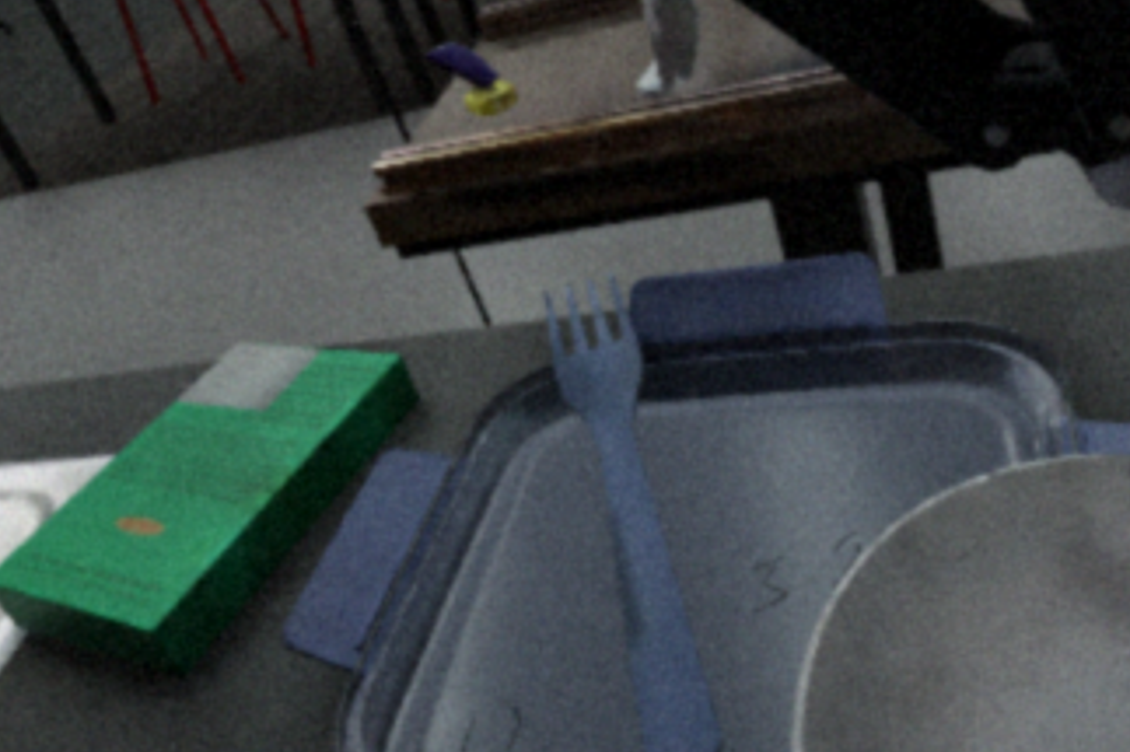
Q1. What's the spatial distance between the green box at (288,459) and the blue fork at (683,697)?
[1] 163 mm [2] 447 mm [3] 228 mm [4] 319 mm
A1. [1]

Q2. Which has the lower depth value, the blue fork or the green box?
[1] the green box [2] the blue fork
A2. [2]

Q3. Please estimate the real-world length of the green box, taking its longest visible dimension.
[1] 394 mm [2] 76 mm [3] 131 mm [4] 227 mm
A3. [3]

